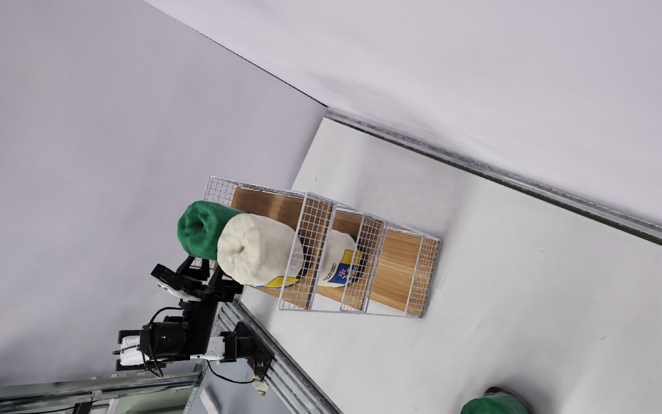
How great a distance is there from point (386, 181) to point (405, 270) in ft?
0.850

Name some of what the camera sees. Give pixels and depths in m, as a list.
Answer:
- shelf (407, 287): 1.057 m

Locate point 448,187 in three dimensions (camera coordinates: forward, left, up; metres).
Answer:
(1.055, -0.294, 0.047)

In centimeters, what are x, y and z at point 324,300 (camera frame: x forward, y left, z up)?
(124.2, 1.8, -27.4)

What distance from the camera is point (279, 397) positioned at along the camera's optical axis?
125.9 centimetres

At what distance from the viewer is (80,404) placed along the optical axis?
4.198 ft

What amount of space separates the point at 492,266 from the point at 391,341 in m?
0.318

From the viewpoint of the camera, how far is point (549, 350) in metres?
0.836

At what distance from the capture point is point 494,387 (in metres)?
0.874

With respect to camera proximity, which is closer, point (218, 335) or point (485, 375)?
point (485, 375)

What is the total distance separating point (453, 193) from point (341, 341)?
0.507 m

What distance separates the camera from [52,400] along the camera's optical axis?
3.915 feet

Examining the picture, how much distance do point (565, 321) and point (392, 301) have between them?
39.1cm

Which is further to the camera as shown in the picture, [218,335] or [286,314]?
[218,335]

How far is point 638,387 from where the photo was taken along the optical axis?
2.412 ft

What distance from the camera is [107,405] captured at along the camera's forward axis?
135.4 cm

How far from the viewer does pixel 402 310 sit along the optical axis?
105.3cm
